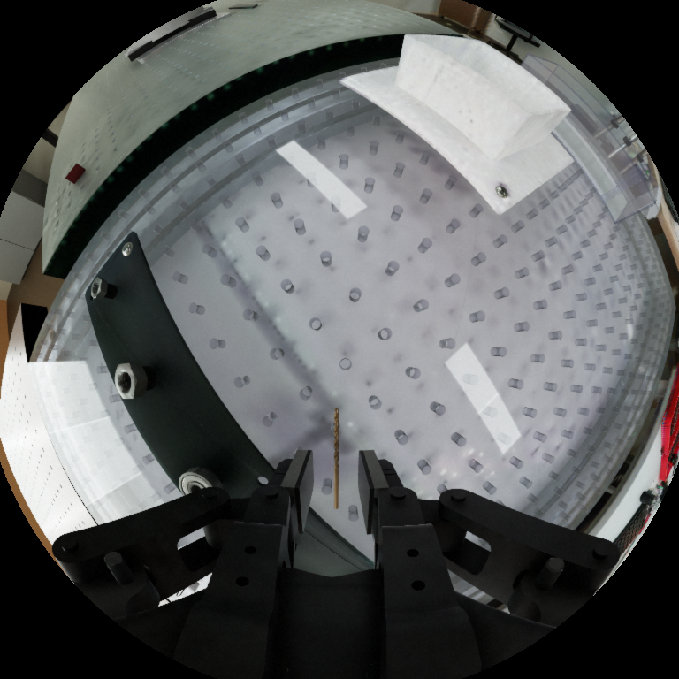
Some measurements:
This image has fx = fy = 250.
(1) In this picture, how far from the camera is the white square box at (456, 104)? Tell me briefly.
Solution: That's 4.1 inches.
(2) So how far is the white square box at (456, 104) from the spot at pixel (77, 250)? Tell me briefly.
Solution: About 13.7 inches apart.
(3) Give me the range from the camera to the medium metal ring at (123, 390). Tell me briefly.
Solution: 3.8 inches.
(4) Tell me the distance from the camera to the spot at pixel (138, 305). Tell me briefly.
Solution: 4.7 inches.
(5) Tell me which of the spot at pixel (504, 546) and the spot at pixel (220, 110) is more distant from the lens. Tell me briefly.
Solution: The spot at pixel (220, 110) is farther.
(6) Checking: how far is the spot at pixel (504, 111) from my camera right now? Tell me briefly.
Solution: Somewhere near 3.2 inches.
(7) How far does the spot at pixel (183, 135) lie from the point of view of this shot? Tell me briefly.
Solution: I'd say 5.3 inches.
